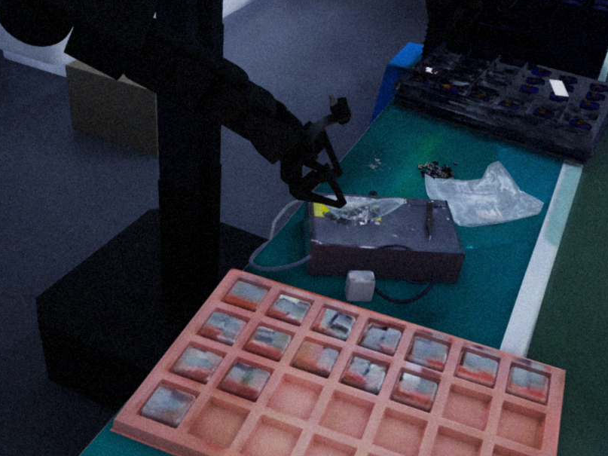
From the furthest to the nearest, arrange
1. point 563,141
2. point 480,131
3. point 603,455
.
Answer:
point 480,131
point 563,141
point 603,455

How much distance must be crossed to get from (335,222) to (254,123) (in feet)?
0.688

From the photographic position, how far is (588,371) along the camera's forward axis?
3.202 ft

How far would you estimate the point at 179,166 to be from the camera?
1.559 m

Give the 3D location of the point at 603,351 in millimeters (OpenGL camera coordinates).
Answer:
(432, -179, -1012)

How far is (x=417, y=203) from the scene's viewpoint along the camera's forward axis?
1.176 meters

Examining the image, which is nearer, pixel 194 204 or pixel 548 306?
pixel 548 306

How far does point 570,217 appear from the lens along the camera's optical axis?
1.305m

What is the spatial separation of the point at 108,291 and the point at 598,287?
3.881ft

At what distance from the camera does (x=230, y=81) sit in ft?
3.201

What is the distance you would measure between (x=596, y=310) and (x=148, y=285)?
3.739 ft

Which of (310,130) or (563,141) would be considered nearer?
(310,130)

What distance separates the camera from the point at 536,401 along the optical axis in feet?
2.914

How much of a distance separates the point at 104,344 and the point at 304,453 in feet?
3.220

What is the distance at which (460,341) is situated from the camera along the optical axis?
963mm

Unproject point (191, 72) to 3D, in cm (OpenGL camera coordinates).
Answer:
(-15.0, 20.6, -95.5)

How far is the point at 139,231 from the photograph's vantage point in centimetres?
202.6
